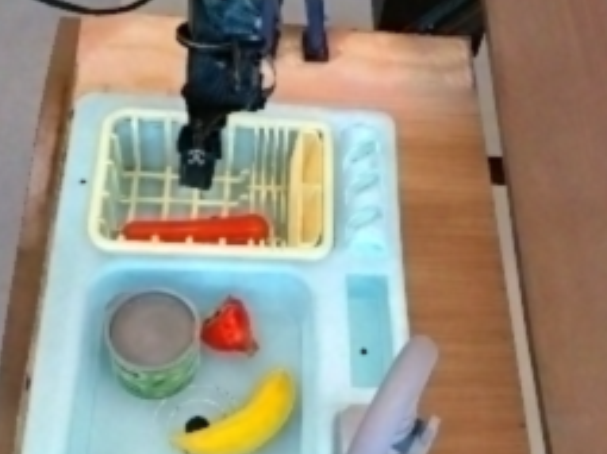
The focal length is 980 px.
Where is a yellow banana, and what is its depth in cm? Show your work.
Pixel: (272, 407)
Edges: (196, 453), (295, 391)
Apparent size = √((295 − 196)² + (453 − 391)²) = 117 px
Physical size ≈ 8.2 cm
Distance = focal length × physical size ÷ apparent size = 980 × 8.2 ÷ 117 = 68.7 cm
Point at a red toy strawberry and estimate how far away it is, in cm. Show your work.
Pixel: (232, 329)
Edges: (212, 310), (254, 352)
Apparent size = √((254 − 212)² + (352 − 310)²) = 59 px
Physical size ≈ 4.6 cm
Distance = focal length × physical size ÷ apparent size = 980 × 4.6 ÷ 59 = 76.4 cm
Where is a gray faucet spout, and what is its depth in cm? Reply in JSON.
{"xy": [417, 357], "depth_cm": 51.8}
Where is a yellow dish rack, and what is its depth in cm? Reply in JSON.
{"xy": [303, 236], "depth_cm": 79.3}
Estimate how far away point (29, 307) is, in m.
0.79
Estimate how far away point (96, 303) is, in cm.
72.1
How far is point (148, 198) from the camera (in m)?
0.80
